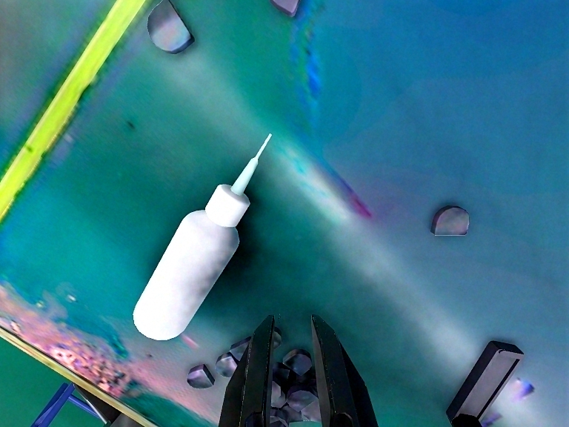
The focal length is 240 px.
> Can you tell how far the white squeeze bottle @ column 214, row 230 is from the camera? Answer in cm. Round it.
12 centimetres
> If I'm looking through this camera, how far away is the point at column 480, row 299? Answer in cm. Round it.
16 centimetres
> What's the distance to the point at column 466, row 155 from the camera position? Answer in cm. Round it.
13 centimetres
> Which has the lower depth value, the point at column 116, row 92 or the point at column 487, row 256?
the point at column 116, row 92
> Quick one: how much further out is the point at column 11, row 297 than the point at column 121, row 185? Answer in cm. Round it.
3 centimetres
> I want to know how far the point at column 98, row 53 is from the camera. Answer in cm. Round it.
12 centimetres
